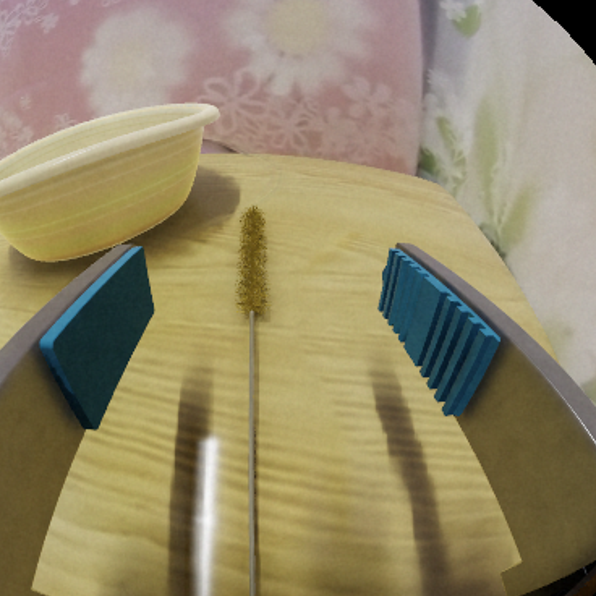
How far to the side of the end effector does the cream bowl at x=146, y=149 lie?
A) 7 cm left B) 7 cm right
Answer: A
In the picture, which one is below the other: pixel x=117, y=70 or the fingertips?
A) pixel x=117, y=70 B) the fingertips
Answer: B
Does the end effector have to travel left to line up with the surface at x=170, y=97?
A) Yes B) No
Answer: A
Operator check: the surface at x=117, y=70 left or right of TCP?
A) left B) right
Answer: A
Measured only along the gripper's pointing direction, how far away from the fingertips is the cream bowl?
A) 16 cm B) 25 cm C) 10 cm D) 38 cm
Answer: C
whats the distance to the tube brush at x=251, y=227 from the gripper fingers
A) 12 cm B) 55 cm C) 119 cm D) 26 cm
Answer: A
